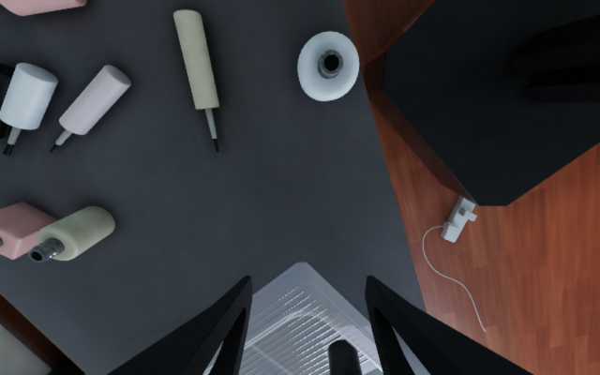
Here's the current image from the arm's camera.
Does the end effector need a leftward or rightward shift to align with the cream bottle at (67,244)? Tell me briefly.
Left, as far as I can tell.

Does the end effector need a leftward or rightward shift to align with the cream brush cap at (194,56)? Tell me briefly.
Left, as far as I can tell.

Does the end effector need a leftward or rightward shift to align with the white brush cap at (26,89)? Tell me briefly.
Left, as far as I can tell.

Does the end effector need a leftward or rightward shift to align with the pale pink brush cap at (94,106)? Tell me briefly.
Left, as far as I can tell.

Does the end effector need a leftward or rightward shift to align with the surface at (10,277)? Tell me briefly.
Left, as far as I can tell.

